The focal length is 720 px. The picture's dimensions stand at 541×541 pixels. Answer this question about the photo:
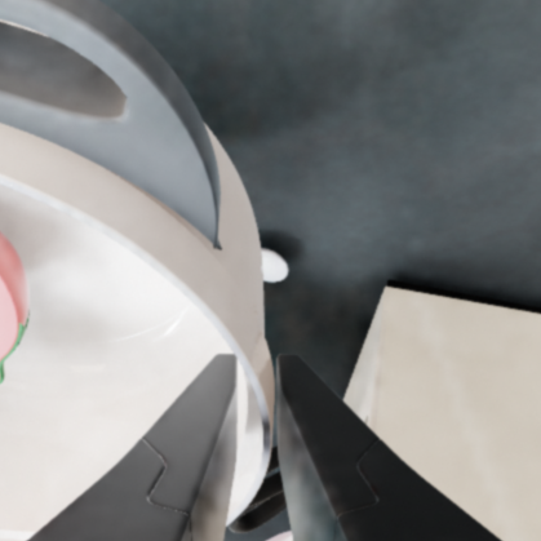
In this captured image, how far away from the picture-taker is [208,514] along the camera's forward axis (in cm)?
9.9

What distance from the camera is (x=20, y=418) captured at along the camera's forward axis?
185mm

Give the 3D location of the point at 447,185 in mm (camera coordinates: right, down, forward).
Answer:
(53, -25, 219)

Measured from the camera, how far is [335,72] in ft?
0.649

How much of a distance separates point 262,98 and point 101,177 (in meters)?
0.118

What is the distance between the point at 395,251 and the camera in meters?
0.240

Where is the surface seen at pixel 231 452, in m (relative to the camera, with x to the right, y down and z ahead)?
(-0.007, 0.031, 0.121)

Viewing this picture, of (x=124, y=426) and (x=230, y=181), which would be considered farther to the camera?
(x=124, y=426)

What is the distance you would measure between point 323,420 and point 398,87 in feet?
0.391

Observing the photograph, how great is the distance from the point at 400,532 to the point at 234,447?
0.159 ft

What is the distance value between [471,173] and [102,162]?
5.70 inches

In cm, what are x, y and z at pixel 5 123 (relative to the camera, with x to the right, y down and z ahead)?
(-3.4, -1.9, 9.2)

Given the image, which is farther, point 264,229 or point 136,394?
point 264,229

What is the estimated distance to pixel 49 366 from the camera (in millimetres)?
193

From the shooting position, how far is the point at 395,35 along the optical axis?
18.8cm

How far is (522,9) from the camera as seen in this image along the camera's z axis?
180 mm

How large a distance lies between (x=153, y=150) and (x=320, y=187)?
5.30 inches

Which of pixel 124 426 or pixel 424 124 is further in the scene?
pixel 424 124

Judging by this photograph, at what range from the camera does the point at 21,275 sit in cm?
15.0

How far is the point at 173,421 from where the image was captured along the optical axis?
0.106 meters

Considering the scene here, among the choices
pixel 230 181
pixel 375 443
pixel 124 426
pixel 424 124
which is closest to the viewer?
pixel 375 443

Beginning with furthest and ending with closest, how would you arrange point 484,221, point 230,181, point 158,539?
point 484,221, point 230,181, point 158,539

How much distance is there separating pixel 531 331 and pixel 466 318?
0.021 m
